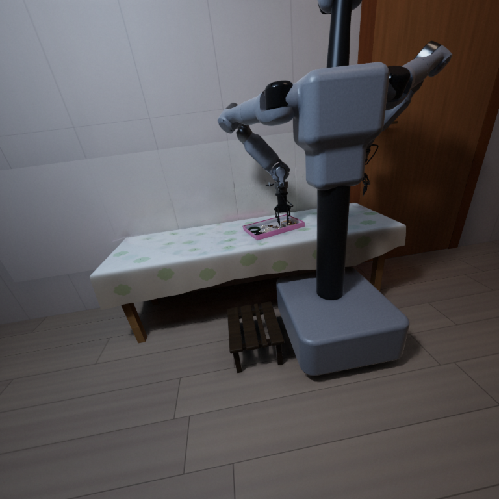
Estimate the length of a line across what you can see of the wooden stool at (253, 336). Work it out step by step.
True span: about 24.8 cm
Opposite edges: (229, 341), (281, 331)
Apparent span = sqrt((281 - 229)^2 + (341 - 331)^2) = 53 px
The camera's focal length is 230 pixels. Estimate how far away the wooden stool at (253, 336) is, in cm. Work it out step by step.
Distance from the camera = focal length * true span / apparent span = 230 * 24.8 / 53 = 107.6 cm
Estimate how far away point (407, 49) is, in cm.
131.1
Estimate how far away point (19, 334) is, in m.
1.590
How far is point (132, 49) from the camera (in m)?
1.169
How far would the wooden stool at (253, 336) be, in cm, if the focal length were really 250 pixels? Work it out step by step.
Distance from the camera = focal length * true span / apparent span = 250 * 24.8 / 53 = 117.0 cm
